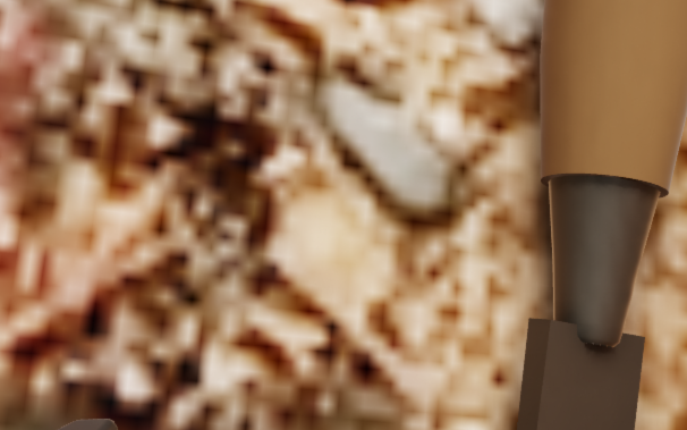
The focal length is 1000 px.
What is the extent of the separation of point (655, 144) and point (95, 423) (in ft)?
0.39

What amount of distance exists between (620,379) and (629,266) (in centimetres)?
2.2

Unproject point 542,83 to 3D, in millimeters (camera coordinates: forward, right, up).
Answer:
(193, 39, 26)

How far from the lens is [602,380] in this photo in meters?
0.18

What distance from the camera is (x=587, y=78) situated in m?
0.18

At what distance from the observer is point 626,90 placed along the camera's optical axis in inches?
7.06

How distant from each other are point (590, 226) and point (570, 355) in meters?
0.02

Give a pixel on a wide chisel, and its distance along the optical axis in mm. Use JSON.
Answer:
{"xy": [646, 60], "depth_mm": 179}

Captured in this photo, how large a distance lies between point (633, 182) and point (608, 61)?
0.02 metres

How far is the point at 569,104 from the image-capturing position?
0.603 ft

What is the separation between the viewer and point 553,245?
0.19 m

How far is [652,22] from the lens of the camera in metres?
0.18

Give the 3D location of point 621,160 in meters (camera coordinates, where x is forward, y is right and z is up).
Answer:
(0.179, 0.050, 0.010)

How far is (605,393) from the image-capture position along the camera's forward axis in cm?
18.5

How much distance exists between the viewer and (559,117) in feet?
0.61
